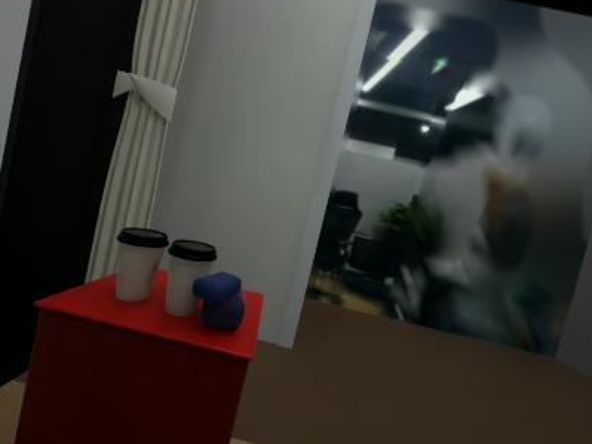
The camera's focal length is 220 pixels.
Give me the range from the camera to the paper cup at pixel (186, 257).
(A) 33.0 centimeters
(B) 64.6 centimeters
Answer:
(A)
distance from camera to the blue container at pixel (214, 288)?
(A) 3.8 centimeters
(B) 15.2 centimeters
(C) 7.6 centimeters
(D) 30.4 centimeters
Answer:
(D)
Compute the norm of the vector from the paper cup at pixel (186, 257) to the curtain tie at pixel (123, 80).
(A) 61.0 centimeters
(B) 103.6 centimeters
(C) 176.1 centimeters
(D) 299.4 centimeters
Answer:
(B)
